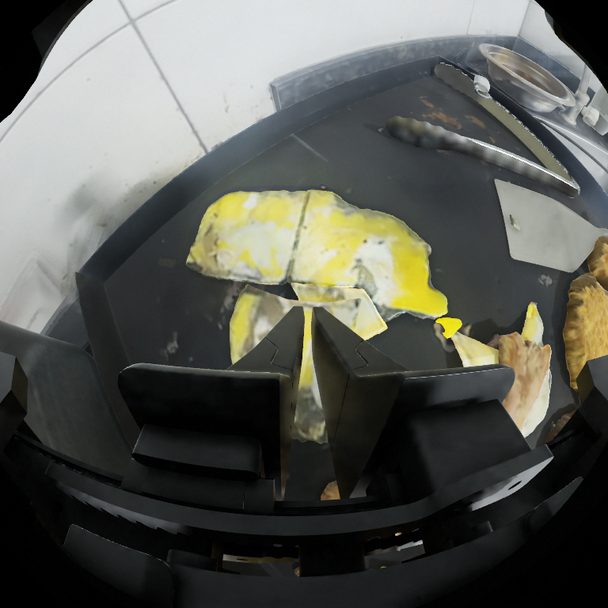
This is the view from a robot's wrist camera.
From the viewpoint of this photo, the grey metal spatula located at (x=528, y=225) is 215 mm away.
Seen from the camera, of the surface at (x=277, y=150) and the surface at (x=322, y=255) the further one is the surface at (x=277, y=150).
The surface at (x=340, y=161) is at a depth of 261 mm.
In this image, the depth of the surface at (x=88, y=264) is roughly 225 mm.
